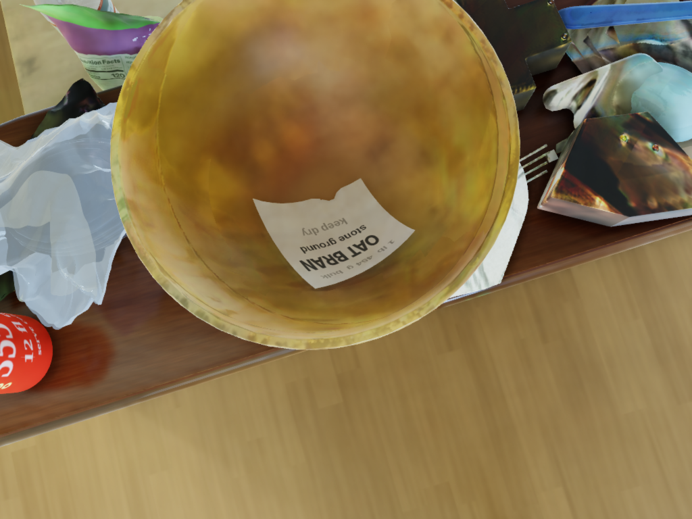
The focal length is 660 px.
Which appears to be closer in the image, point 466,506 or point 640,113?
point 640,113

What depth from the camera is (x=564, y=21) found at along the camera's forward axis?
553 mm

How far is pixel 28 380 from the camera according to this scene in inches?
21.32

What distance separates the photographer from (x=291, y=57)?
54.6cm

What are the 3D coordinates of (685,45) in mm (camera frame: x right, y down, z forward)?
(296, -187, 576)

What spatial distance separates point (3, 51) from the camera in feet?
5.777

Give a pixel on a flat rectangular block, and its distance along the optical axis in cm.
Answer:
[609,151], 52.6 cm

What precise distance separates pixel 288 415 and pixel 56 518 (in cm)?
59.9

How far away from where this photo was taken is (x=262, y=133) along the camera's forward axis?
0.568 metres

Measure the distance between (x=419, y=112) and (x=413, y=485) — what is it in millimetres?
1203

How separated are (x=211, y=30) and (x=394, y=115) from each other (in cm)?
16.1

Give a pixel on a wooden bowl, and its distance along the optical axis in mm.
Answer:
(294, 199), 572 mm

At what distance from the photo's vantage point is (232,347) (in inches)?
22.36

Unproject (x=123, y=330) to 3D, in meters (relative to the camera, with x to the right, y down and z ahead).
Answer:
(-0.194, 0.062, 0.576)

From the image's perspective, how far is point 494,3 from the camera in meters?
0.554

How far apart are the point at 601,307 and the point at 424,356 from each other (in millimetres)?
445

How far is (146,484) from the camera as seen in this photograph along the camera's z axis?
1573 mm

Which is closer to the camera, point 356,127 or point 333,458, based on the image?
point 356,127

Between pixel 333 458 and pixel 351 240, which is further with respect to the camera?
pixel 333 458
